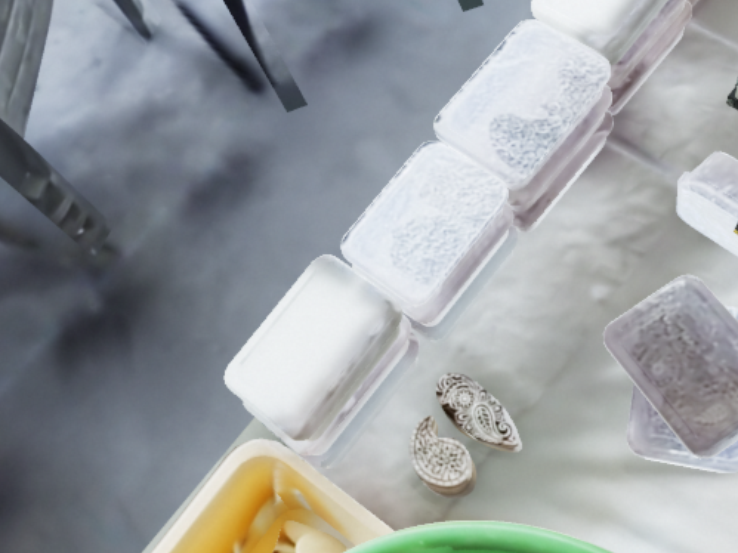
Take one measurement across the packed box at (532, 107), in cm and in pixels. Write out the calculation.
True span ~ 9.6 cm
Edges: (482, 64), (567, 137)
Span in the image = sqrt((567 - 482)**2 + (137 - 64)**2) = 112 px
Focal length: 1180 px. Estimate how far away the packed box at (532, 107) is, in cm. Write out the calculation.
Distance from the camera = focal length * true span / span in the image = 1180 * 9.6 / 112 = 101.1 cm
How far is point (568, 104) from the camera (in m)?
0.989
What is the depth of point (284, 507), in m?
1.018
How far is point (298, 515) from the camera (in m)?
1.020
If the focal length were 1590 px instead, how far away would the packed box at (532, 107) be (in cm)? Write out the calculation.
Distance from the camera = focal length * true span / span in the image = 1590 * 9.6 / 112 = 136.3 cm
